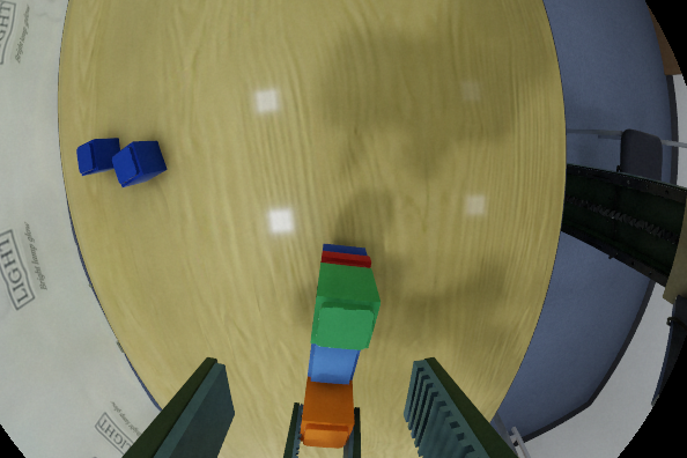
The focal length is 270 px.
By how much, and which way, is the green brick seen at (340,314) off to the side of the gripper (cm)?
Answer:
0.9 right
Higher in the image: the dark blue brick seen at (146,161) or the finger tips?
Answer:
the dark blue brick seen at (146,161)
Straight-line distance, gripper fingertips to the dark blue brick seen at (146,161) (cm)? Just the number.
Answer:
22.9
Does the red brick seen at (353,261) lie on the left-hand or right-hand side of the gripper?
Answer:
right
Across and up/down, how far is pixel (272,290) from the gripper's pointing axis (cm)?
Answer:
4.9 left / 2.8 down
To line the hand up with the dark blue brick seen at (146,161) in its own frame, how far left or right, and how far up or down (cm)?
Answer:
15.7 left / 9.8 up
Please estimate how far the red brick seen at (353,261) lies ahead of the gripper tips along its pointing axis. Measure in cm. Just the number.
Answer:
9.7
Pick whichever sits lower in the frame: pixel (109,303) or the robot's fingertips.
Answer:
the robot's fingertips
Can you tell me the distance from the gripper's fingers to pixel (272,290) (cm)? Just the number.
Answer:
19.4
